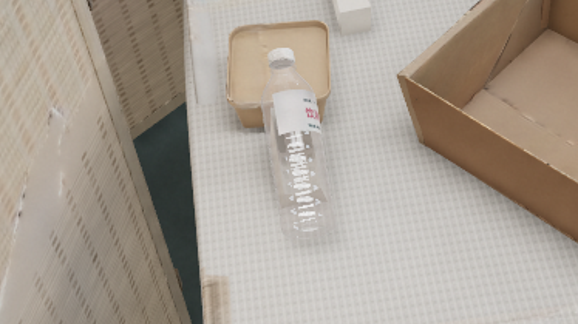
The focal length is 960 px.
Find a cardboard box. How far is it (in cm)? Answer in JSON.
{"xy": [509, 82], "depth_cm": 112.2}
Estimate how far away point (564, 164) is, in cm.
104.4
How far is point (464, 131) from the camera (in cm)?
98.7
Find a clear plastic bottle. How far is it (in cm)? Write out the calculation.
Pixel: (302, 212)
Edge pixels: (281, 60), (311, 238)
Apparent size = √((311 - 281)² + (238 - 60)²) = 181 px
Real size ≈ 19.3 cm
Distance from the camera = focal length × real size / apparent size = 960 × 19.3 / 181 = 102.4 cm
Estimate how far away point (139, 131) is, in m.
2.050
